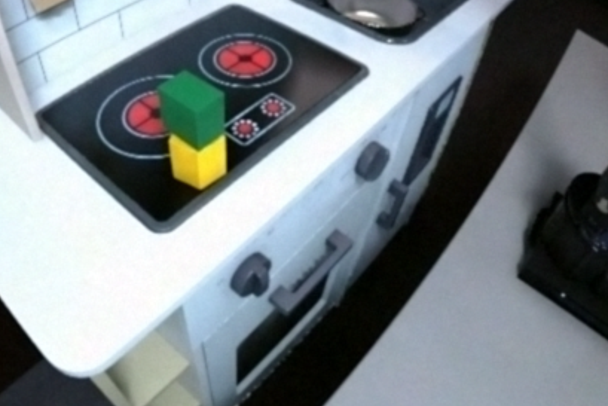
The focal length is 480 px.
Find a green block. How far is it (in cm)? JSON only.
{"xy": [185, 112], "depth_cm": 30.7}
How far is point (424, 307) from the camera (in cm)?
42.8
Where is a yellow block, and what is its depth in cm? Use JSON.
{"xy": [201, 173], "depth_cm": 34.4}
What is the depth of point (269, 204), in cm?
35.5
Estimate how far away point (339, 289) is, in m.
0.81
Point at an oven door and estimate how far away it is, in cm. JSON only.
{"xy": [296, 310], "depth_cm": 68.8}
